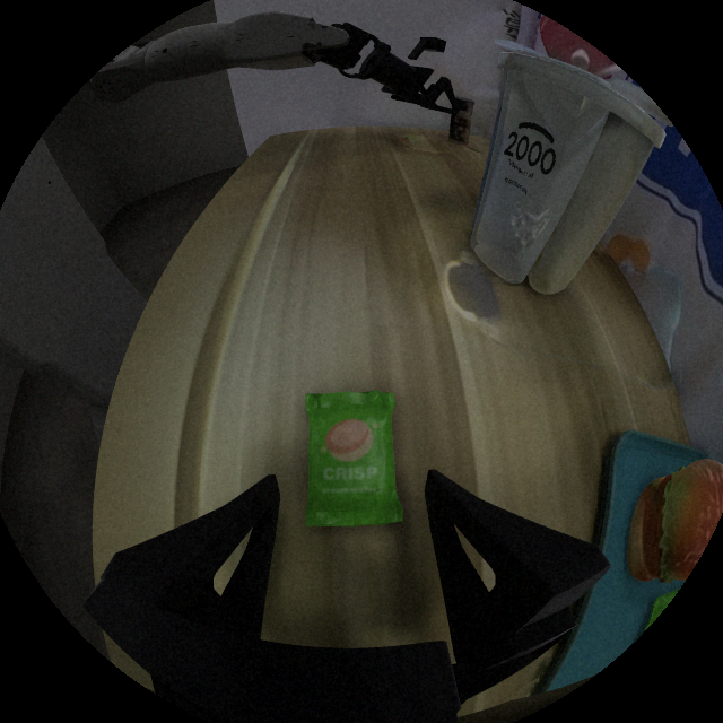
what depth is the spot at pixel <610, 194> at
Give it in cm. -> It's roughly 9.8 cm from the lens.
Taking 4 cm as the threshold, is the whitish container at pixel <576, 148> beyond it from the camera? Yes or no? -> yes
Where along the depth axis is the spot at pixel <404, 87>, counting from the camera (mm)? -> Roughly 258 mm from the viewpoint.
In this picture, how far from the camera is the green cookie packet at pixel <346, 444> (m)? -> About 0.133 m from the camera.
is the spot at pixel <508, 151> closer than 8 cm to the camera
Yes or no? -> no
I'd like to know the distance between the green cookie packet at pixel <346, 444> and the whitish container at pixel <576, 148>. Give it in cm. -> About 22.1 cm.
